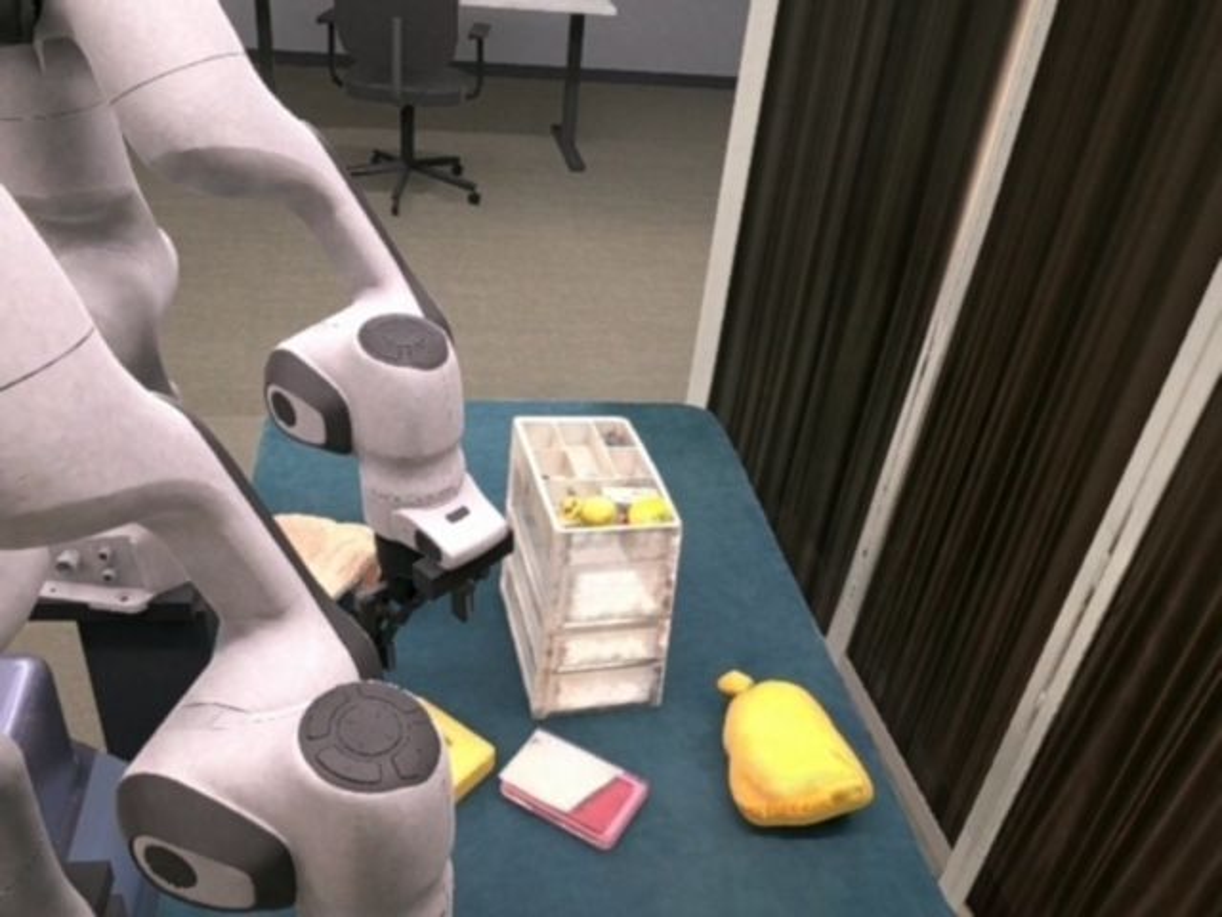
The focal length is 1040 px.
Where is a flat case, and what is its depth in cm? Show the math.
Pixel: (581, 805)
Edges: (515, 756), (631, 818)
Apparent span = √((631 - 515)² + (818 - 756)²) = 132 px
Actual span ≈ 12.9 cm
Depth = focal length × actual span / apparent span = 1040 × 12.9 / 132 = 101.6 cm
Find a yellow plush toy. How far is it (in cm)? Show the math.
Pixel: (821, 776)
Edges: (786, 682), (806, 823)
Apparent span = √((806 - 786)² + (823 - 682)²) = 142 px
Actual span ≈ 14.3 cm
Depth = focal length × actual span / apparent span = 1040 × 14.3 / 142 = 104.7 cm
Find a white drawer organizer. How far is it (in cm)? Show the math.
Pixel: (577, 652)
Edges: (579, 712), (601, 416)
Apparent span = √((601 - 579)² + (712 - 416)²) = 297 px
Actual span ≈ 31.9 cm
Depth = focal length × actual span / apparent span = 1040 × 31.9 / 297 = 111.7 cm
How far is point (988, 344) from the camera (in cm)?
167.3
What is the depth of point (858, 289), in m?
1.904
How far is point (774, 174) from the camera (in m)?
1.979
